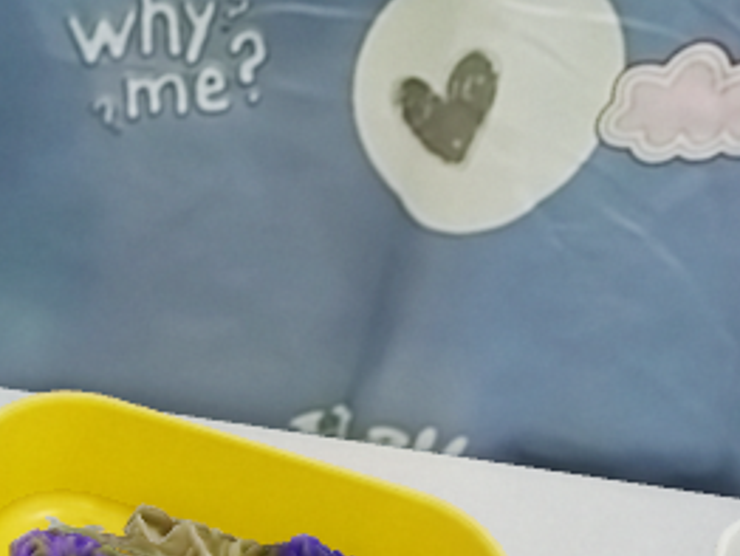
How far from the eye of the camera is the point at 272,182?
0.66 m

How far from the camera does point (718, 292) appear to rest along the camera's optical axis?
2.395 ft

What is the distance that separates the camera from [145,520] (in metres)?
0.63

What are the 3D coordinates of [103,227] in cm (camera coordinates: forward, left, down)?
(66.3, 12.8, -2.4)

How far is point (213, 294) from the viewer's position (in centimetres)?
69.8

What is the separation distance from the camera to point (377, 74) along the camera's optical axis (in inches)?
25.22

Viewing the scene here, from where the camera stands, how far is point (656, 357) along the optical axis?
74.7 centimetres

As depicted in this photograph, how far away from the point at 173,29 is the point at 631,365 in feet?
0.99

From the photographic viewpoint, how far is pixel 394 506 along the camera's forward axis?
24.80 inches

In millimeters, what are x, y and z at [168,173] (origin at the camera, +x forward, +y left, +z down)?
(650, 94, -49)

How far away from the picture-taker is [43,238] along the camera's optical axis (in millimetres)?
666

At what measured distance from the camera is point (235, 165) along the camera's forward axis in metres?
0.66

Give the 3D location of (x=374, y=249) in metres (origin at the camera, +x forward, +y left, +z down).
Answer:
(0.692, -0.001, -0.013)
